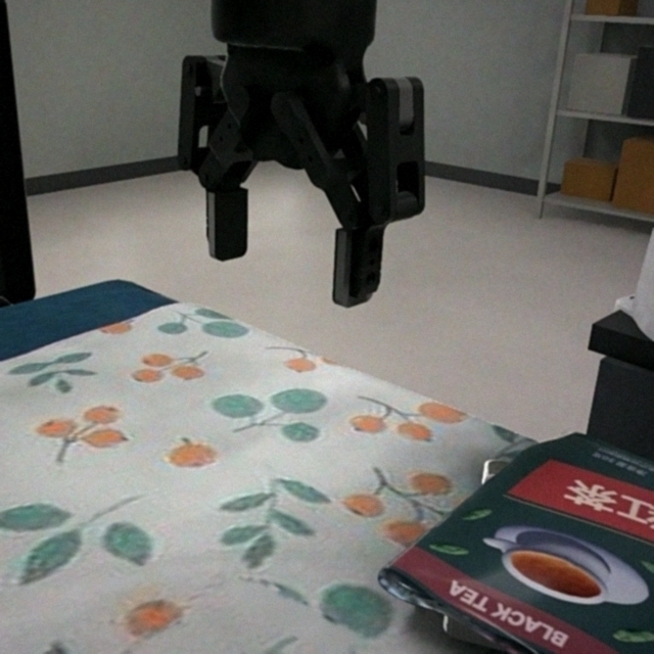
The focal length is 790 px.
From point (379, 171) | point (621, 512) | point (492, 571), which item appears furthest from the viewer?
point (621, 512)

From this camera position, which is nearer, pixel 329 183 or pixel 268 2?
pixel 268 2

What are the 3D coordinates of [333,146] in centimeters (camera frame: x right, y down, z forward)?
(0.3, -8.3, 36.1)

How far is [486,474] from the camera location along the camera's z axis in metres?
0.402

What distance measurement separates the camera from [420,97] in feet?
1.091

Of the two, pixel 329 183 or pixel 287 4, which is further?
pixel 329 183

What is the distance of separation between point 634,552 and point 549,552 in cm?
3.6

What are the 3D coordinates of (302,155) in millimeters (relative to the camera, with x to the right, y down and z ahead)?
(-11, -76, 352)

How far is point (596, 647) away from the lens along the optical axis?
0.276 metres

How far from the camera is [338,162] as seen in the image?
13.77 inches

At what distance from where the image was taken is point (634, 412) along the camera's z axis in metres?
0.572

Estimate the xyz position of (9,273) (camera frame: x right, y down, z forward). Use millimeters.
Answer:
(-504, -85, 1253)

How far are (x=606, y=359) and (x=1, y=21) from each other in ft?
3.203

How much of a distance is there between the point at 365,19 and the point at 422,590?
0.237 metres

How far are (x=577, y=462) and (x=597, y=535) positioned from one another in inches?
2.44

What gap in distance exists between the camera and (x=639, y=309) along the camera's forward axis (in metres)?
0.593

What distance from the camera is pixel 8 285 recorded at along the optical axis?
1263mm

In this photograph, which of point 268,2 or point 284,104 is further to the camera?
point 284,104

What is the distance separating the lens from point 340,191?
348 mm

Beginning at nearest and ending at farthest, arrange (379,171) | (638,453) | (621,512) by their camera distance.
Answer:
1. (379,171)
2. (621,512)
3. (638,453)

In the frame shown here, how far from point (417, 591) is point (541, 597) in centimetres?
4.6

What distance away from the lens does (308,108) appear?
1.151 feet
